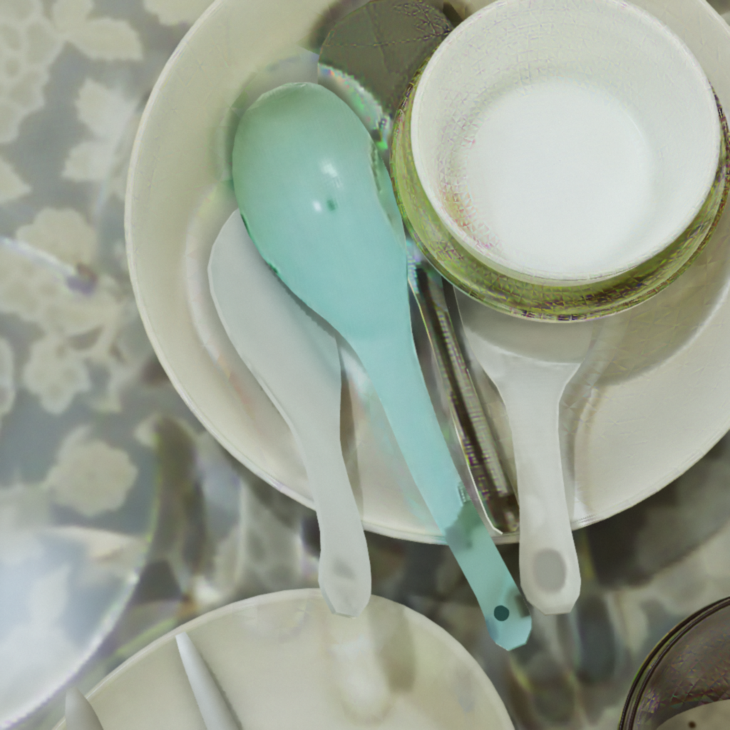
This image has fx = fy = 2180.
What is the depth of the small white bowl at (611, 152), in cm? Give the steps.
Physical size: about 10.1 cm
Opposite edges: (411, 143), (719, 143)
Apparent size = 719 - 411 = 308 px
Depth = focal length * physical size / apparent size = 2180 * 10.1 / 308 = 71.5 cm
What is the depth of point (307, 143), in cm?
78.2
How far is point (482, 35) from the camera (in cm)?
73.4
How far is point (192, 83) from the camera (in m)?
0.759
